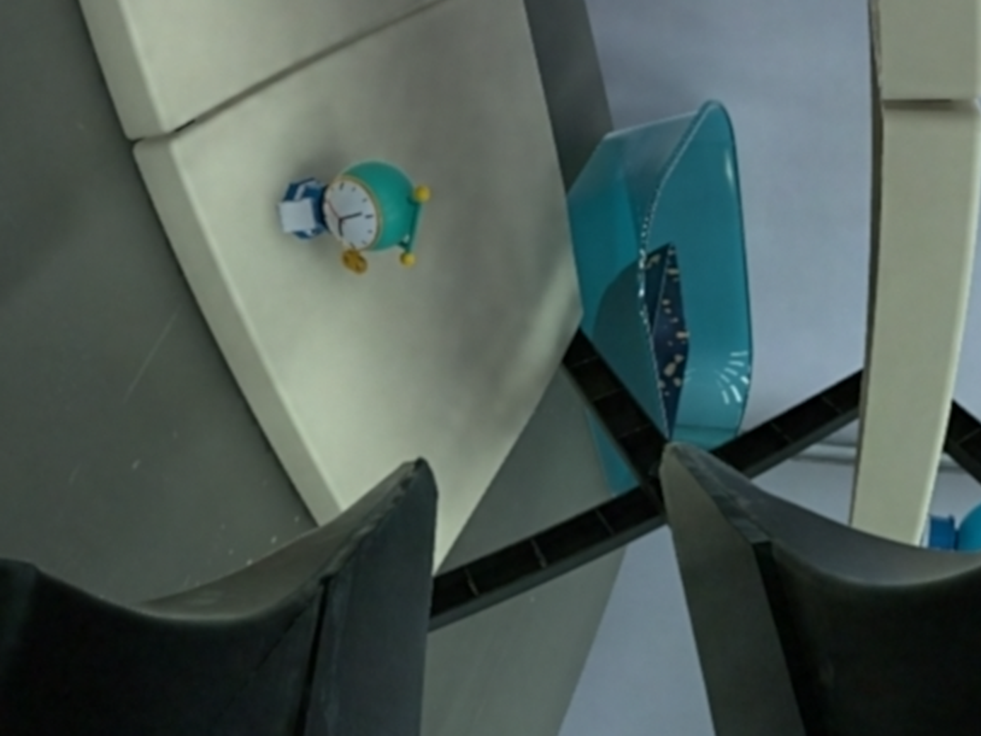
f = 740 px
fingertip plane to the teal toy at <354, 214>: 9.6 centimetres
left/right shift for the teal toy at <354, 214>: 5.3 centimetres to the left
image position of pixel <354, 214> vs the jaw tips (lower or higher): higher
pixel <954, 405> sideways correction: 23.0 centimetres to the right
